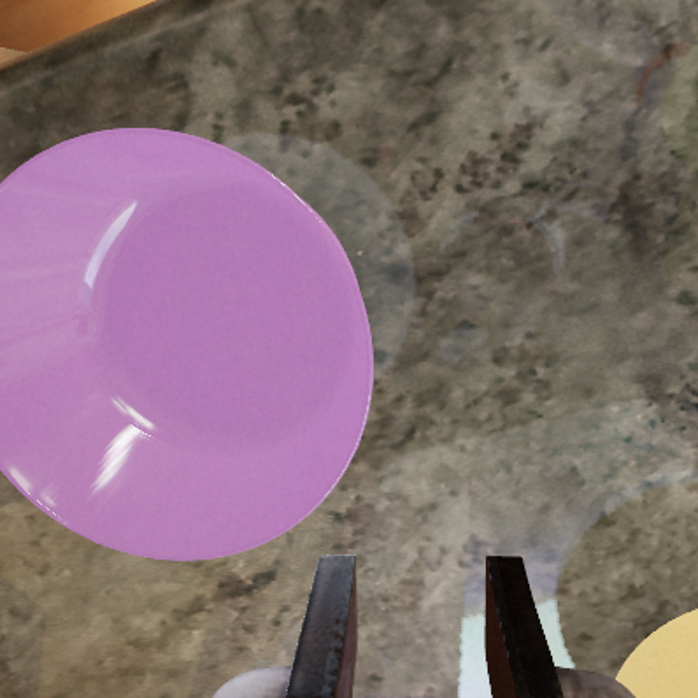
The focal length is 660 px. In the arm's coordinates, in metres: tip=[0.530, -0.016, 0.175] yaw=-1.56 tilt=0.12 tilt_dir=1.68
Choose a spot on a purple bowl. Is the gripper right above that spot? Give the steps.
Purple bowl: pixel (72, 300)
Where the gripper would land: (447, 414)
Error right in the image ≈ -0.124 m
Error up in the image ≈ 0.038 m
Image right, in the arm's axes = (cos(yaw), sin(yaw)) = (cos(-1.56), sin(-1.56)) = (0.011, -1.000)
Image up, in the arm's axes = (-sin(yaw), cos(yaw)) = (1.000, 0.011)
Move = error right × image right + error up × image up = -0.124 × (0.011, -1.000) + 0.038 × (1.000, 0.011) = (0.037, 0.124) m
New position = tip + move = (0.530, -0.016) + (0.037, 0.124) = (0.567, 0.108) m
Distance to move = √(0.037² + 0.124²) = 0.129 m
Lined up (within 0.02 m)? 0.129 ≥ 0.02, so no
